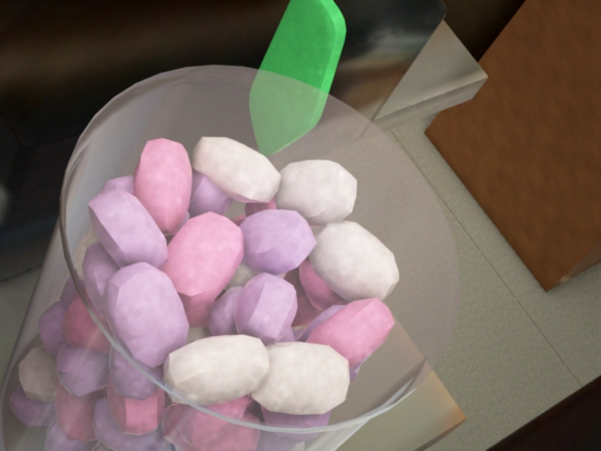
Q: is pixel <528, 329> behind pixel <93, 84> depth-wise
A: yep
Q: From the camera, how far is pixel <414, 139>? Report lengths in feet.
A: 6ft
Q: Tell me how far into the scene pixel <3, 28> sits, measured from the camera. Report lengths in feet.
A: 1ft
Q: Depth reading at pixel <60, 26>? Report lengths in feet.
A: 1ft
Q: Compute the depth of pixel <531, 321> in camera coordinates. Report lengths in feet.
A: 5ft
